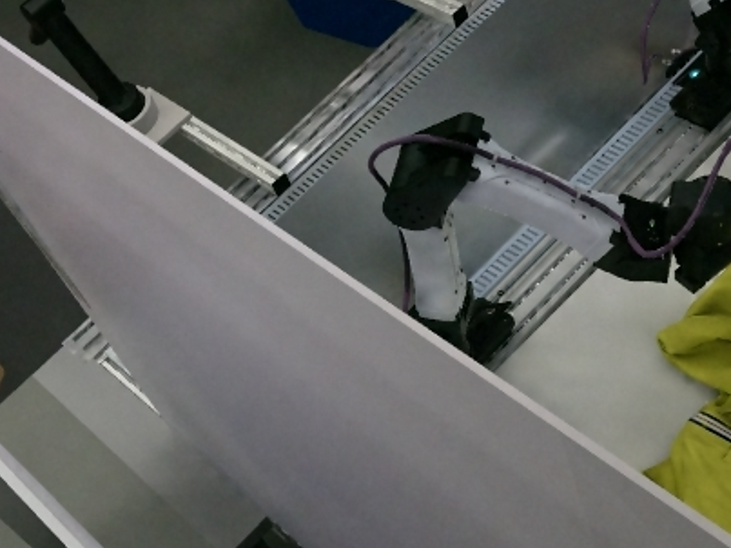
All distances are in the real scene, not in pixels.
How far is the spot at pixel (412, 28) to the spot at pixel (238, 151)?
0.37 metres
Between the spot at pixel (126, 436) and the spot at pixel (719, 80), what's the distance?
1.00 metres
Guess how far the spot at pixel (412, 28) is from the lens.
2.24 metres
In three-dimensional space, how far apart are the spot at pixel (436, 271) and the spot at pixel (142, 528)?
0.57 metres
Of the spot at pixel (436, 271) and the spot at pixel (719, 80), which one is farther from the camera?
the spot at pixel (719, 80)
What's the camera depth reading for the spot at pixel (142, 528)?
1.77 metres
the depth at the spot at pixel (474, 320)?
1.80 metres
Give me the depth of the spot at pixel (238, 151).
2.15 metres
